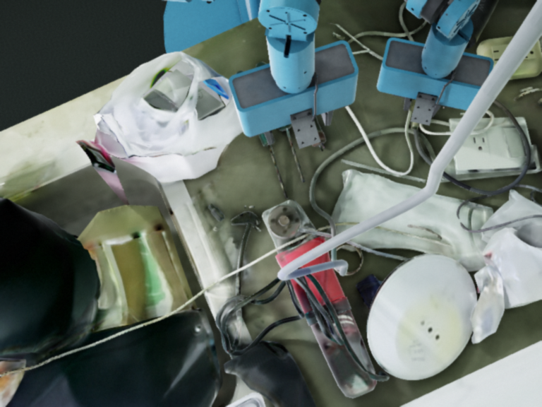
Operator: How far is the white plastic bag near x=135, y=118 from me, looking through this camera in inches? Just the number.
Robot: 42.0
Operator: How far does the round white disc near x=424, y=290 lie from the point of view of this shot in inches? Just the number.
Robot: 41.7
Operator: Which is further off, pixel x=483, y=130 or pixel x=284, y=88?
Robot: pixel x=483, y=130
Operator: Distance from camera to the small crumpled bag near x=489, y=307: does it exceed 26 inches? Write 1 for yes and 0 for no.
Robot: 1
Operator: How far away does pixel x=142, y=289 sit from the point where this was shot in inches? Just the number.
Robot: 45.5
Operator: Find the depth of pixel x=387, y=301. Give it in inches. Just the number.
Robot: 41.0
